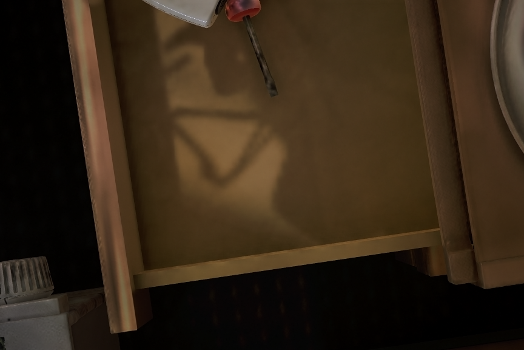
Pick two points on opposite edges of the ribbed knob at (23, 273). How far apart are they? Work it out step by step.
Real span ≈ 2.8 cm
Endpoints: (21, 258), (27, 294)
Apparent span = √((27 − 21)² + (294 − 258)²) = 36 px
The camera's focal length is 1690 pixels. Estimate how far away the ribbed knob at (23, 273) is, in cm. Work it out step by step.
Distance from the camera = focal length × real span / apparent span = 1690 × 2.8 / 36 = 131.4 cm
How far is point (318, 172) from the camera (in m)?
1.374
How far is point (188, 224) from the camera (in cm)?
137.2
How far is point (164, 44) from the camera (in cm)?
137.5
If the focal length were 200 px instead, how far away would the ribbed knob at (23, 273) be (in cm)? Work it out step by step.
Distance from the camera = focal length × real span / apparent span = 200 × 2.8 / 36 = 15.6 cm
